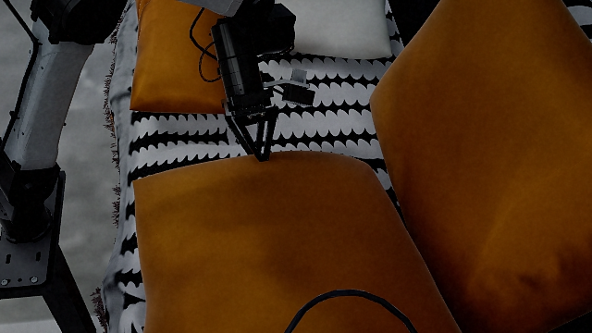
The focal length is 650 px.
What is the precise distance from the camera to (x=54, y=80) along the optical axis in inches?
30.26

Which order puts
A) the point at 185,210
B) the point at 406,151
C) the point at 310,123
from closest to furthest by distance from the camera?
the point at 185,210 < the point at 406,151 < the point at 310,123

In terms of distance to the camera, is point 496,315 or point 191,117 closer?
point 496,315

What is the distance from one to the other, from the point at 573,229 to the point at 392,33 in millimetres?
745

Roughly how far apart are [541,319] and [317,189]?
31.5 cm

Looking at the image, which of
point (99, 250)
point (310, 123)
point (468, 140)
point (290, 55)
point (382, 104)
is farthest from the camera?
point (99, 250)

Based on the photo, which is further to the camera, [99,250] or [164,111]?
[99,250]

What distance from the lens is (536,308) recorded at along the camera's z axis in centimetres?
71.3

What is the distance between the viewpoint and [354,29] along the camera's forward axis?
1.178m

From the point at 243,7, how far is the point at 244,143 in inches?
8.65

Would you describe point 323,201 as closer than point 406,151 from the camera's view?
Yes

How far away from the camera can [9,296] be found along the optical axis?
0.886m

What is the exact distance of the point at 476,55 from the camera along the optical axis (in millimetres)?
812

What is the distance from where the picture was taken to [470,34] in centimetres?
83.6

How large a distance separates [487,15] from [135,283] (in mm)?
609

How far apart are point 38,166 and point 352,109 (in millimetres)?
549

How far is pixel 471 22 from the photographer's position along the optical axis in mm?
843

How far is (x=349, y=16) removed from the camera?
1.190 m

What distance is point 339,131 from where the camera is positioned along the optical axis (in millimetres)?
1124

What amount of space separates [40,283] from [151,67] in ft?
1.266

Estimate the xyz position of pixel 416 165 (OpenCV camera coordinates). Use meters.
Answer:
(0.168, -0.002, 0.901)

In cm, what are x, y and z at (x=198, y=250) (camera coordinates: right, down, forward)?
(-11.7, 10.0, 77.8)

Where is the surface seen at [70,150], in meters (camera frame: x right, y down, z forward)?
(-0.547, -0.039, 1.575)
